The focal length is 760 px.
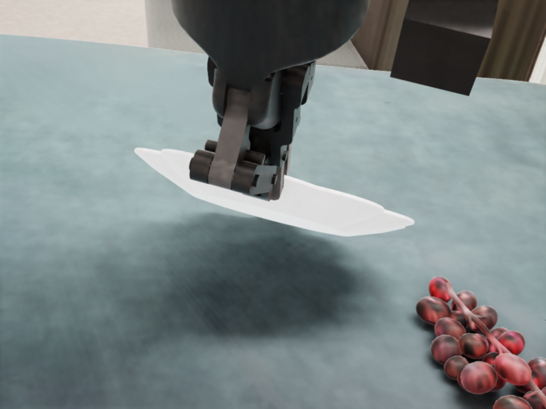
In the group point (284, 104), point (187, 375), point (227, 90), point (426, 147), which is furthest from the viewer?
point (426, 147)

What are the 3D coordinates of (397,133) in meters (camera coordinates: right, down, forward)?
(0.117, -0.067, 0.714)

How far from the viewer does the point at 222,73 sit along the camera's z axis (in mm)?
272

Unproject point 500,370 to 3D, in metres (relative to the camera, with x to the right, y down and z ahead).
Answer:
(0.126, 0.092, 0.419)

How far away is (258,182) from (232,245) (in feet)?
0.767

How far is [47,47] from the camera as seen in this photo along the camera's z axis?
76.1 cm

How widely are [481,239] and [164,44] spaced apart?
39.44 inches

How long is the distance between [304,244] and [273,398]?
0.491 feet

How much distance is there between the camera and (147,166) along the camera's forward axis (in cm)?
60.0

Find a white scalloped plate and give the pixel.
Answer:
[308,207]

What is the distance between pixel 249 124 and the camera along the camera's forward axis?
286 millimetres

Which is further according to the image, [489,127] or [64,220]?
[489,127]

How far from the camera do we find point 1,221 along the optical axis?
51.5cm

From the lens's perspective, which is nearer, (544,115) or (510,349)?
(510,349)

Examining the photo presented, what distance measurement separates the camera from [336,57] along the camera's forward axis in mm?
1523

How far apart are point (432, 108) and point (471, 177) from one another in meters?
0.134

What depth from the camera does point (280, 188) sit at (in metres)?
0.378

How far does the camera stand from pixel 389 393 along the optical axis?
43.4cm
